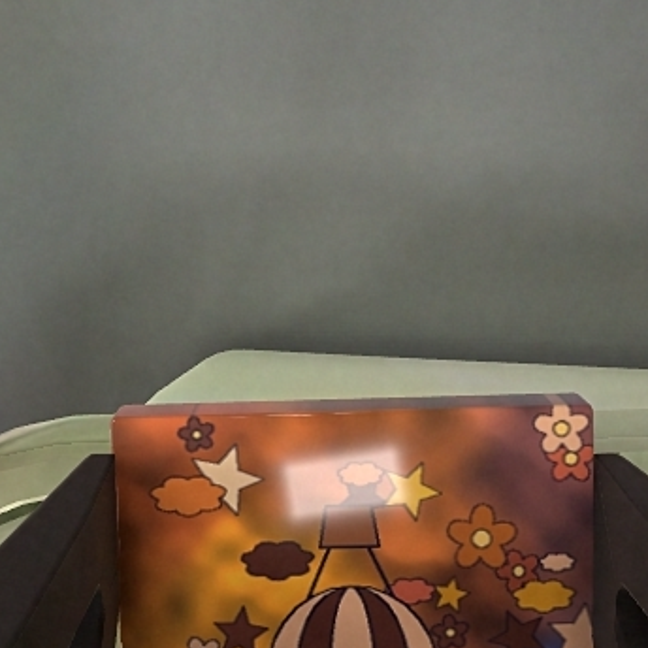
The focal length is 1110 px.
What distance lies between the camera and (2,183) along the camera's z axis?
34.0 centimetres

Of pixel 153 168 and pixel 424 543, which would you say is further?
pixel 153 168

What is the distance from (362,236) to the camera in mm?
346

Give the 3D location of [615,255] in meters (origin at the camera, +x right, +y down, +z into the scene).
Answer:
(0.090, -0.022, 0.349)

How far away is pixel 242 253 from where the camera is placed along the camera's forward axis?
34.7cm

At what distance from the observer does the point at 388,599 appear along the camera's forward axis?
12.6 cm

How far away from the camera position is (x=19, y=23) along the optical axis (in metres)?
0.33

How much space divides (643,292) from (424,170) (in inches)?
3.11

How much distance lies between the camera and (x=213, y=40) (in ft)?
1.09

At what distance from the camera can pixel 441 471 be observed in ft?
0.41

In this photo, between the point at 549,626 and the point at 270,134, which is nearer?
the point at 549,626

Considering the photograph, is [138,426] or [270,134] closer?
[138,426]

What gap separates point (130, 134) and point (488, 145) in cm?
11.0

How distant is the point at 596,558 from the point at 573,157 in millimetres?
236

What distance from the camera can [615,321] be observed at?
354 mm

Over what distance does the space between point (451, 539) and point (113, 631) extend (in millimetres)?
38

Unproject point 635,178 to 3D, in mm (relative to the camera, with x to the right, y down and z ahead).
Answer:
(96, -45, 344)

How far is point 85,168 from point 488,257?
0.13 metres

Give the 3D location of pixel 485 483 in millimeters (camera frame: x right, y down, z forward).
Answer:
(18, 17, 124)

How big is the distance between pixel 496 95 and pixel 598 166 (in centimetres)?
3.9

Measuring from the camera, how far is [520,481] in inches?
4.88
